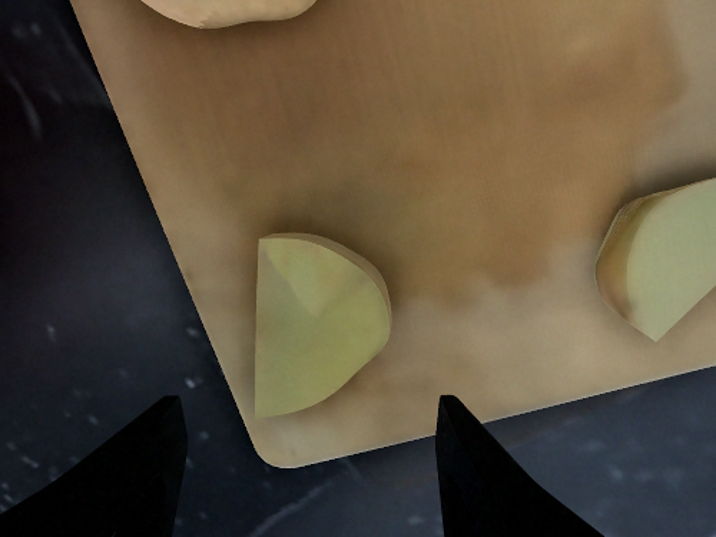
Q1. In the wrist cam view, is the spot at x=569, y=26 up or down from where the gripper points, and by how much? Roughly is fine.
A1. Up 0.07 m.

Q2. Does the TCP fall short of the large potato slice at x=312, y=310 after 0.03 m along its heading?
A2. Yes.

Q3. Teleop check — nudging the hand 0.02 m forward, would it still be short of the spot at x=686, y=390?
A3. Yes.

Q4. Would you say the thick potato end slice at x=653, y=294 is left or right of the gripper?
A4. Right.

Q5. Ignoring left-right and up-down, how far ahead of the fingers along the tool axis is the spot at x=569, y=26? Roughly is fine.
A5. 0.06 m.

Q6. How far apart are the fingertips and the spot at x=563, y=486? Roughly is fine.
A6. 0.12 m.

Q7. What's the forward offset of the thick potato end slice at x=653, y=294 from the fingertips along the tool axis? Roughly is fine.
A7. 0.04 m.

